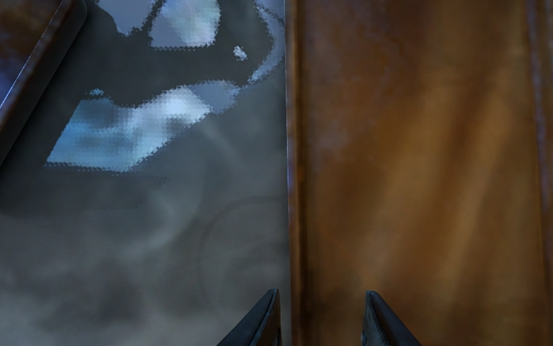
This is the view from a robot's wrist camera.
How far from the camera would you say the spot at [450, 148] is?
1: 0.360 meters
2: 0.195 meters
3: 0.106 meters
3
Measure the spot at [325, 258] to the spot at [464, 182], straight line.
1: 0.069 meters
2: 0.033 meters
1
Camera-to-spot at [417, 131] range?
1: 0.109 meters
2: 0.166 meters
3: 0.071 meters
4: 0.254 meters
1
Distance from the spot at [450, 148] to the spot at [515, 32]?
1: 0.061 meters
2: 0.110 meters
1
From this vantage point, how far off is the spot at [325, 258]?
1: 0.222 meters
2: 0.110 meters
2
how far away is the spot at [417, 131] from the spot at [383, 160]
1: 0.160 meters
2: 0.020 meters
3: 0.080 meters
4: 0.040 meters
2
